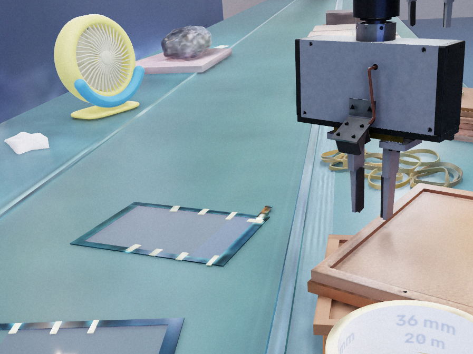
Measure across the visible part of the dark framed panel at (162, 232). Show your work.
Actual span ≈ 22.2 cm
Opposite edges: (87, 231), (252, 235)
Span in pixels = √((252 - 87)² + (235 - 231)²) = 165 px
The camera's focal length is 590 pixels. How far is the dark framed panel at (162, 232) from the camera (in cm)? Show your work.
Depth = focal length · actual span / span in pixels = 590 · 22.2 / 165 = 79.4 cm
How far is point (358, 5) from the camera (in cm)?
52.3
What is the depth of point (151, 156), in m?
1.095
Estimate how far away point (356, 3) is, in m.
0.525
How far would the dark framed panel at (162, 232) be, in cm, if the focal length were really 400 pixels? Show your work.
Depth = focal length · actual span / span in pixels = 400 · 22.2 / 165 = 53.8 cm
